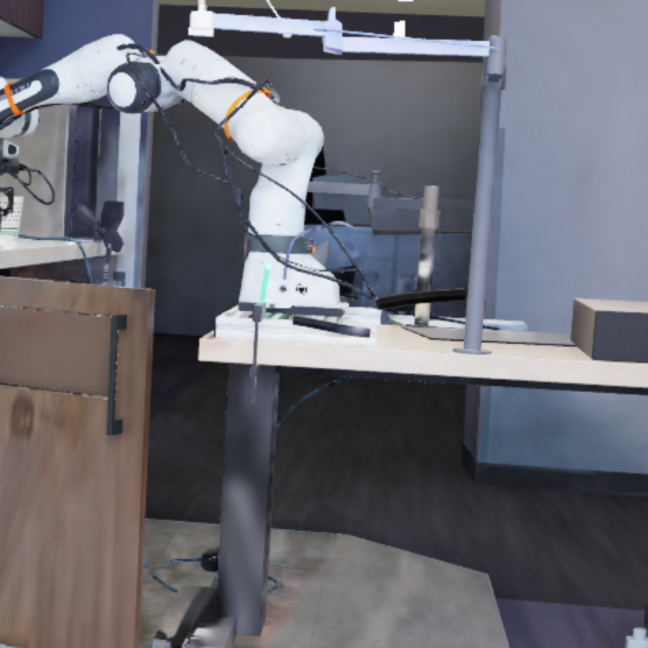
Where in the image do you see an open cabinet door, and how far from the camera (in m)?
(23, 599), 2.988 m

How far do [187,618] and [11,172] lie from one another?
1.053 metres

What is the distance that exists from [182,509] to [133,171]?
111.5cm

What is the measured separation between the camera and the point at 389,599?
406.7cm

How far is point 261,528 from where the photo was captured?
315.0 centimetres

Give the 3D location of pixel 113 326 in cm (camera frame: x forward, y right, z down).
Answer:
(282.3, -37.9, 0.4)

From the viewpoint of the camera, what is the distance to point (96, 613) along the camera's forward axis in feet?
9.551

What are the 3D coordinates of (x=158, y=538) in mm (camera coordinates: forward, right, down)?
(4611, -487, 634)

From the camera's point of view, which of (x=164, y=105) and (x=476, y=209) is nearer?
(x=476, y=209)

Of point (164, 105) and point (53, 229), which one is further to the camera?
point (53, 229)

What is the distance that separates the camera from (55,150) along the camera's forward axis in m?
4.317

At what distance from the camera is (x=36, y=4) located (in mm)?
4678

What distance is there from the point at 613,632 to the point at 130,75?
5.997 feet

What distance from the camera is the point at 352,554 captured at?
15.037 feet

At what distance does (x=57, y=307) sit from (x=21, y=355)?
0.443 ft

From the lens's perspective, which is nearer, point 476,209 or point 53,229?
point 476,209

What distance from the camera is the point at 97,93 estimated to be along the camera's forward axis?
3323 millimetres

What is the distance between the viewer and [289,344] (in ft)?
9.444
